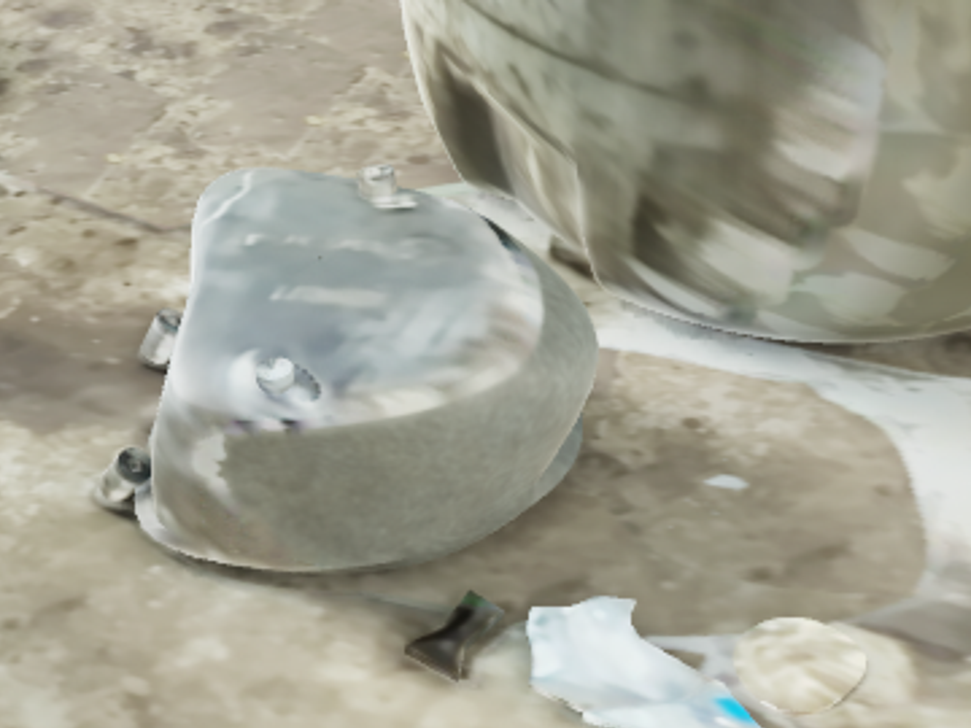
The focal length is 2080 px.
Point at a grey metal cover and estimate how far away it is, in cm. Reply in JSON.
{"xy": [387, 351], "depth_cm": 72.8}
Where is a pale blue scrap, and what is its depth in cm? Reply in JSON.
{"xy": [602, 683], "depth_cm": 71.8}
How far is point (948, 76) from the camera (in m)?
0.75
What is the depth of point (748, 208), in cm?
80.1
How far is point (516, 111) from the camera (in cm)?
84.3
